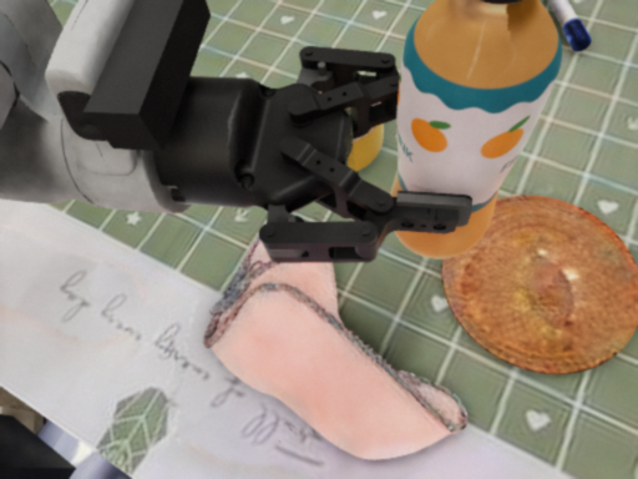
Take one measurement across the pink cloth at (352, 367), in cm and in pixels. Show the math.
True size ≈ 20.6 cm
Edge pixels: (231, 283), (449, 435)
Size in the image = √((449 − 231)² + (435 − 283)²) = 266 px
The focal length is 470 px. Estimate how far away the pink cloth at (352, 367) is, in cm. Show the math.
Depth = focal length × true size / size in the image = 470 × 20.6 / 266 = 36.4 cm
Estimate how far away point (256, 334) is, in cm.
37.5
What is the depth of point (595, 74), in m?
0.475
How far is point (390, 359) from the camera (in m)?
0.371
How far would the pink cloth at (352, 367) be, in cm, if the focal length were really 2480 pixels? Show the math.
Depth = focal length × true size / size in the image = 2480 × 20.6 / 266 = 192.1 cm
